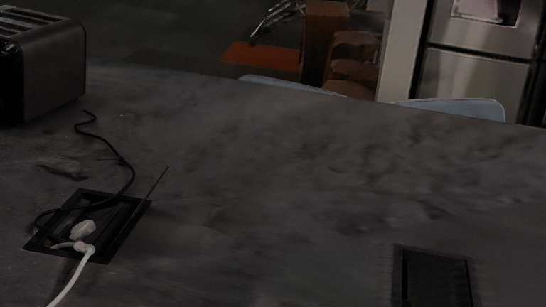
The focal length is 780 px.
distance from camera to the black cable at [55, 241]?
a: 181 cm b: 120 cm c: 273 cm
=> b
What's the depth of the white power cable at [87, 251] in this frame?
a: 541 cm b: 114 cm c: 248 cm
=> b
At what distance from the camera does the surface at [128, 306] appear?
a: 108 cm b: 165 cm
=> a
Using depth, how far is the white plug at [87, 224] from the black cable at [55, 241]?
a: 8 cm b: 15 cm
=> a
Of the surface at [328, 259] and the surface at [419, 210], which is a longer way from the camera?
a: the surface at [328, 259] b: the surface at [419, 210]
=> b
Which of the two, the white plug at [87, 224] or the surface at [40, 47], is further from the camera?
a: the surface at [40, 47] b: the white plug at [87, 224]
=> a
